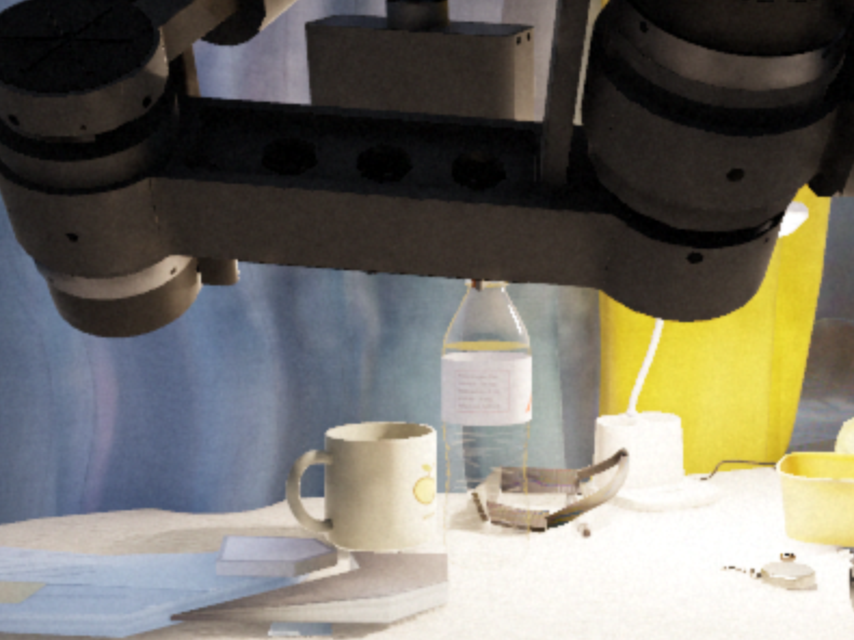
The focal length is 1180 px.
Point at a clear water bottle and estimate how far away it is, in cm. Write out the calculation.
Position in the image: (491, 504)
Edge pixels: (443, 427), (529, 427)
Apparent span = 529 − 443 = 86 px
True span ≈ 6.2 cm
Depth = focal length × true span / apparent span = 1180 × 6.2 / 86 = 85.1 cm
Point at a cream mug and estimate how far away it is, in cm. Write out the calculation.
Position in the image: (370, 457)
Edge pixels: (285, 486), (436, 486)
Apparent span = 436 − 285 = 151 px
True span ≈ 11.6 cm
Depth = focal length × true span / apparent span = 1180 × 11.6 / 151 = 90.6 cm
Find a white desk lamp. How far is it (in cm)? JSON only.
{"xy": [654, 435], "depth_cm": 108.2}
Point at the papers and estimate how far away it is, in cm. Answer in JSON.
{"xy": [167, 582], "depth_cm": 76.8}
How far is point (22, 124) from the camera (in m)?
0.427
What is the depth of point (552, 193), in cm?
46.9
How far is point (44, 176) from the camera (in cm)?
44.1
